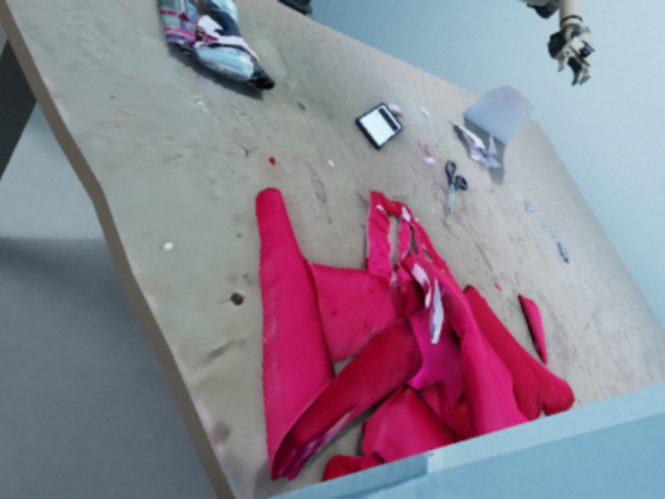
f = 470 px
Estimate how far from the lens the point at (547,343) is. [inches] 44.9 inches
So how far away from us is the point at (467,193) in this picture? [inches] 48.8 inches
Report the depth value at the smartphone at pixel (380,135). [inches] 40.2 inches
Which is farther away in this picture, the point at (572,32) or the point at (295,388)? the point at (572,32)
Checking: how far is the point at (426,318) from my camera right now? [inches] 32.1 inches
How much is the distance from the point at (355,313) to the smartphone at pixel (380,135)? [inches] 19.1 inches
